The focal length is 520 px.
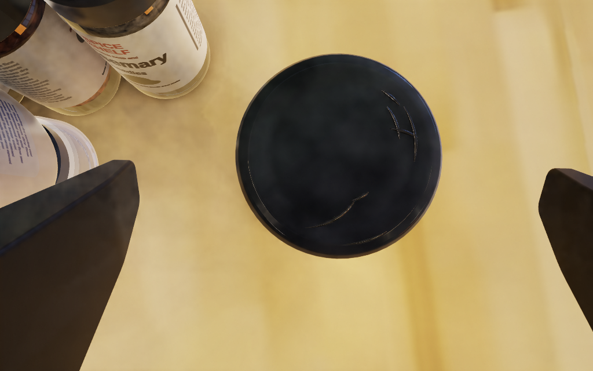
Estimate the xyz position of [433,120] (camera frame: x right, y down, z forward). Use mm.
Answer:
(36, -17, 136)

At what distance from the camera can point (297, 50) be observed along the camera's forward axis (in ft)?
0.89

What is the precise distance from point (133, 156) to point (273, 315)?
0.11 m

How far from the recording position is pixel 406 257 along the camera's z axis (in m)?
0.26

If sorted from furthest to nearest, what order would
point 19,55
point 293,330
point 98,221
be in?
point 293,330
point 19,55
point 98,221

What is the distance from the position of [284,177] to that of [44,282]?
0.07 m

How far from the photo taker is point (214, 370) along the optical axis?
254 mm

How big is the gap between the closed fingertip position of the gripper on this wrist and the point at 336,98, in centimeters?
3.5

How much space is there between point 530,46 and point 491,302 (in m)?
0.13

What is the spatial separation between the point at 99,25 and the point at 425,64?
0.17 meters

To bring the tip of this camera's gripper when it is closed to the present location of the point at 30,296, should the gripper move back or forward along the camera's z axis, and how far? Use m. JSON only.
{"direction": "back", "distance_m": 0.039}

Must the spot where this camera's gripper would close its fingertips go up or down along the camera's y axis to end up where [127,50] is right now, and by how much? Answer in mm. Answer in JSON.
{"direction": "up", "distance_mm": 50}

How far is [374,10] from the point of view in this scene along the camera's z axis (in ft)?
0.89

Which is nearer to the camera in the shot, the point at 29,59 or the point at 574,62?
the point at 29,59

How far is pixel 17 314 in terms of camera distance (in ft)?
0.23

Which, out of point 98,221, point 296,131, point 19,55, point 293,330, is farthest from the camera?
point 293,330

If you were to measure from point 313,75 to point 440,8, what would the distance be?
16.7cm

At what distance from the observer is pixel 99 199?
8.9cm

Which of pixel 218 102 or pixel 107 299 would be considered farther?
pixel 218 102

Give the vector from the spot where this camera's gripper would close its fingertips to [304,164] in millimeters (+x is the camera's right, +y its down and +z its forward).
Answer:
(-7, -6, 24)

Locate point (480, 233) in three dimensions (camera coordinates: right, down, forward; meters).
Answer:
(0.093, 0.024, 0.262)

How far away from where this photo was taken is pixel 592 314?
0.09 meters

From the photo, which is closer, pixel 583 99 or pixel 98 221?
pixel 98 221

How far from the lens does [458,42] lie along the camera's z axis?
0.890 feet

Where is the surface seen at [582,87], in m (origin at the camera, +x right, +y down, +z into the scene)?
(0.148, -0.051, 0.270)

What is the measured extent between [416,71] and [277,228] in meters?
0.17

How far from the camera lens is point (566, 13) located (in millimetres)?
274
